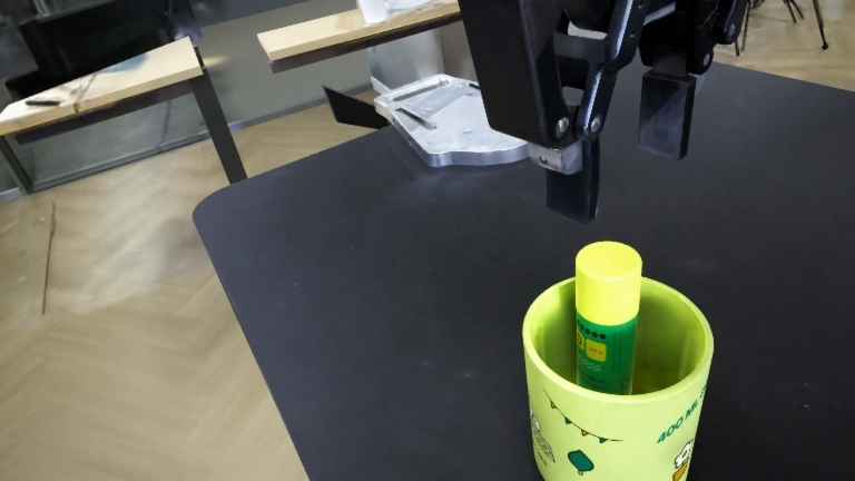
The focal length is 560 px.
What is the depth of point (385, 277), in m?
0.486
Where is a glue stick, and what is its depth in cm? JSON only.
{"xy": [615, 363], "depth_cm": 28.9}
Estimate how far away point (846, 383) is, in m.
0.333
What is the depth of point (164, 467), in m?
1.260
